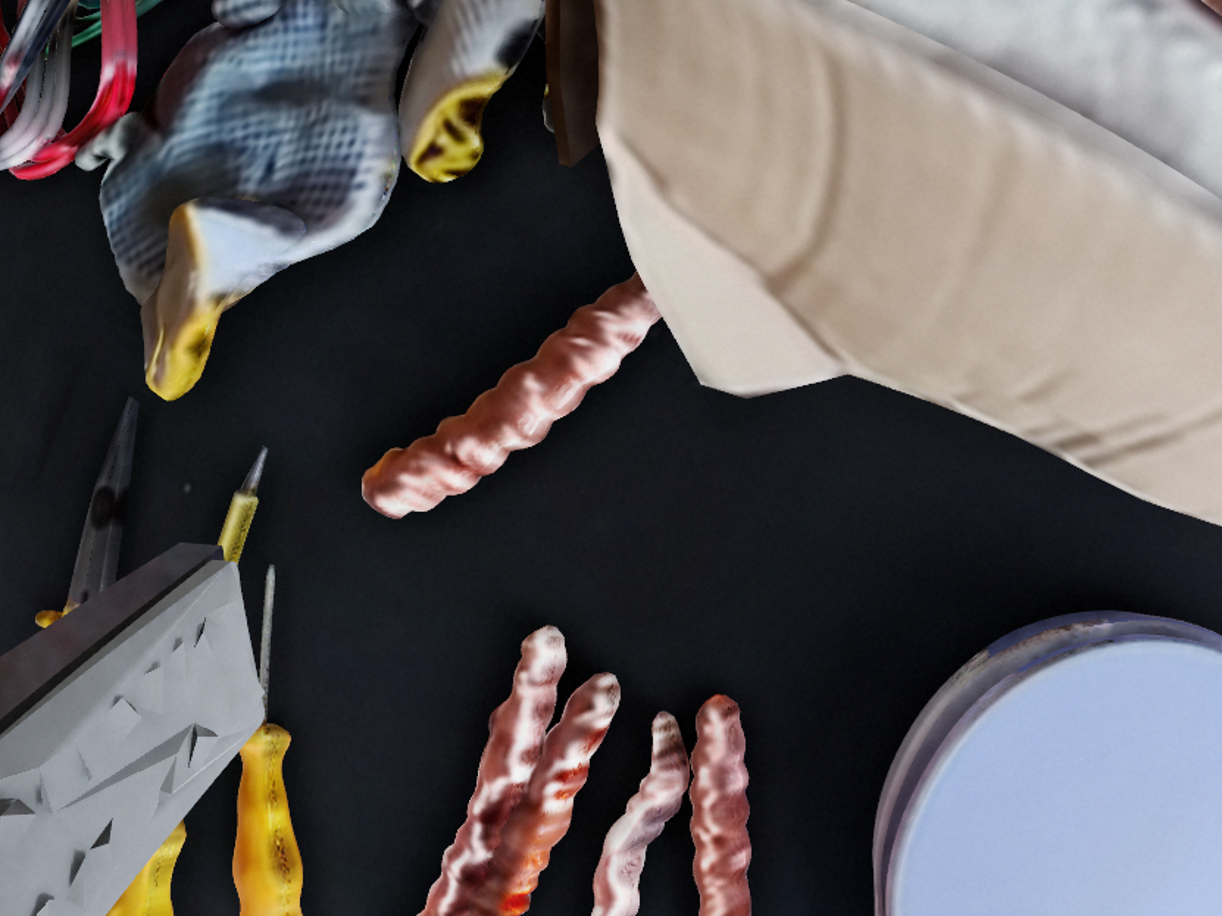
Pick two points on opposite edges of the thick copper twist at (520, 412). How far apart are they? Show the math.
Physical size ≈ 2.2 cm
Opposite edges: (498, 382), (542, 440)
Apparent size = √((542 - 498)² + (440 - 382)²) = 73 px
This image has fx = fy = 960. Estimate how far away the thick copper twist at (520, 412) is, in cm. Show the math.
Depth = focal length · physical size / apparent size = 960 · 2.2 / 73 = 28.9 cm
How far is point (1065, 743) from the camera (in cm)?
24.1
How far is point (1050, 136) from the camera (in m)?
0.110
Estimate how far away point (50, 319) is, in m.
0.300
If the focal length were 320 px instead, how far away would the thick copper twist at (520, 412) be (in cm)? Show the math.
Depth = focal length · physical size / apparent size = 320 · 2.2 / 73 = 9.6 cm
